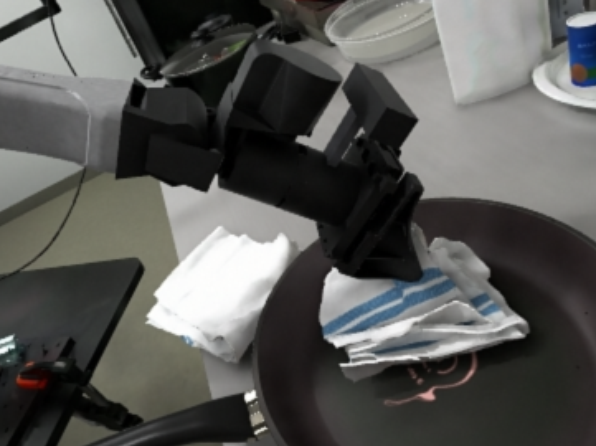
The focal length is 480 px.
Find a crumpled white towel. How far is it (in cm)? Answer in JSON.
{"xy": [448, 322], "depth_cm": 42.6}
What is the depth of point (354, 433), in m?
0.409
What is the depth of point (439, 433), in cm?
38.2
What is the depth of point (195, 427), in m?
0.400
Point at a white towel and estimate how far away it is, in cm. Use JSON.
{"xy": [230, 268], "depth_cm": 62.1}
